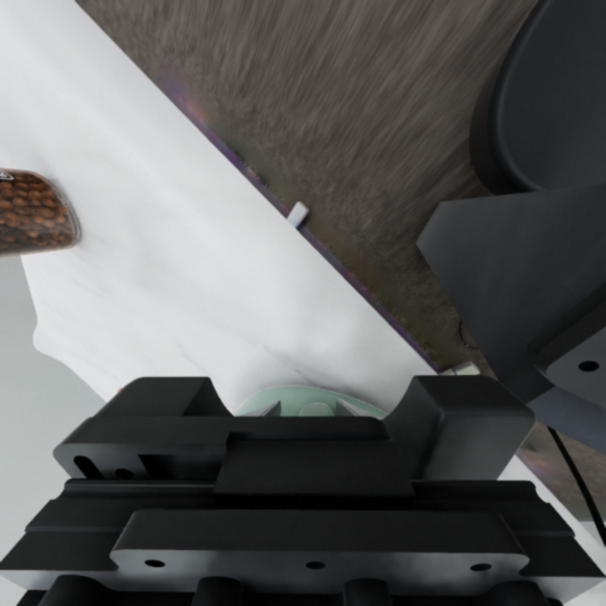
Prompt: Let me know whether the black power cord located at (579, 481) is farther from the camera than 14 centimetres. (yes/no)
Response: yes

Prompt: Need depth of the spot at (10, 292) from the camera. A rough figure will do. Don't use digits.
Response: one hundred seven centimetres

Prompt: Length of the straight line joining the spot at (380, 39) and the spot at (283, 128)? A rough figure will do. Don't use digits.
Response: thirty-five centimetres

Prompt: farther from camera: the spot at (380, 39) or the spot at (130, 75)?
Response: the spot at (380, 39)

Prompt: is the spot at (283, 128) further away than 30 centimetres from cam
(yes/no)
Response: yes

